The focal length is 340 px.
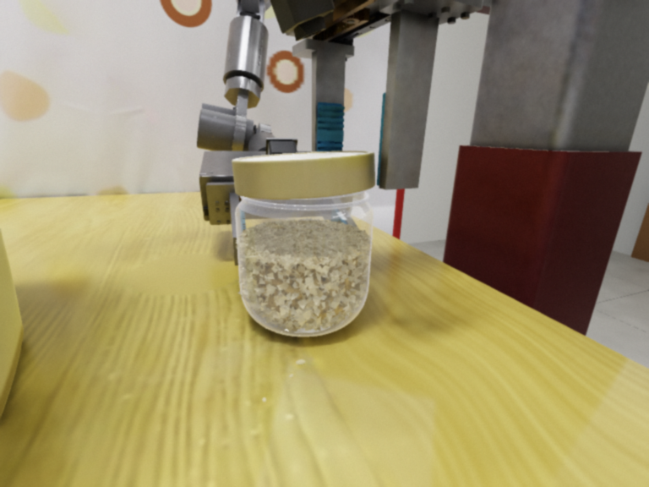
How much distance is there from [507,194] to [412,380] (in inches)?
10.77

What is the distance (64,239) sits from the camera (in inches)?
14.53

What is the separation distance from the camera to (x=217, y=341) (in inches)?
7.87

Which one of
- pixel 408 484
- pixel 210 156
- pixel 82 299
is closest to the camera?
pixel 408 484

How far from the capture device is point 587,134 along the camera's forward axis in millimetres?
327

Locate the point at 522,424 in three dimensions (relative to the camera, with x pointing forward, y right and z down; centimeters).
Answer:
(14.8, 8.7, 7.9)

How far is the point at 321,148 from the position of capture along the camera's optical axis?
9.63 inches

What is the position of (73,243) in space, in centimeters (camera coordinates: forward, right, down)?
(35.7, -26.5, 0.0)

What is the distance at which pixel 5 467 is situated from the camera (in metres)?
0.123

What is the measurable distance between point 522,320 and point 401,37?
7.59 inches

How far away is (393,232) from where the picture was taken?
86.5cm

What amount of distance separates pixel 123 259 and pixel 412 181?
0.913ft

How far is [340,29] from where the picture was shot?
0.687 ft

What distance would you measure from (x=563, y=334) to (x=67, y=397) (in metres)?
0.278

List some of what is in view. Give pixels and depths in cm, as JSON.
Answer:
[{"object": "beige jar lid", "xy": [324, 179], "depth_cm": 16.3}]

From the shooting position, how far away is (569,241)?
0.352 m

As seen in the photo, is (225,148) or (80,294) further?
(225,148)

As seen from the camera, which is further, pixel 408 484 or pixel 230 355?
pixel 230 355
